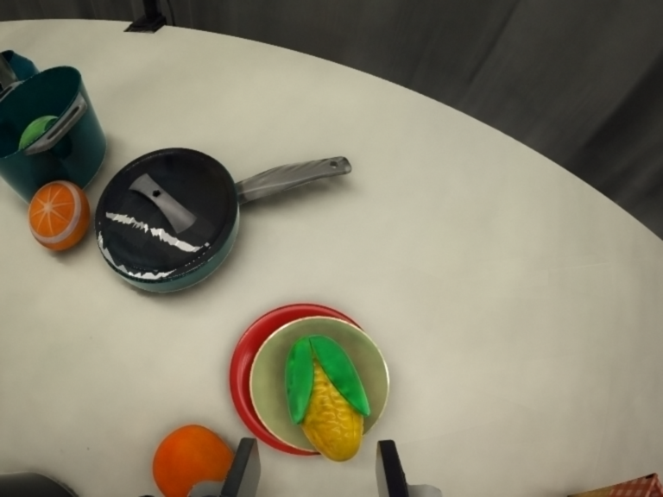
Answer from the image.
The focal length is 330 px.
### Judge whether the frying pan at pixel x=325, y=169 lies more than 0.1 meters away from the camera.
yes

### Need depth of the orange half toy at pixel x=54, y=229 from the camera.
roughly 0.193 meters

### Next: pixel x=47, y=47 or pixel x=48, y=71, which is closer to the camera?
pixel x=48, y=71

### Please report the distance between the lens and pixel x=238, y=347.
roughly 0.210 meters

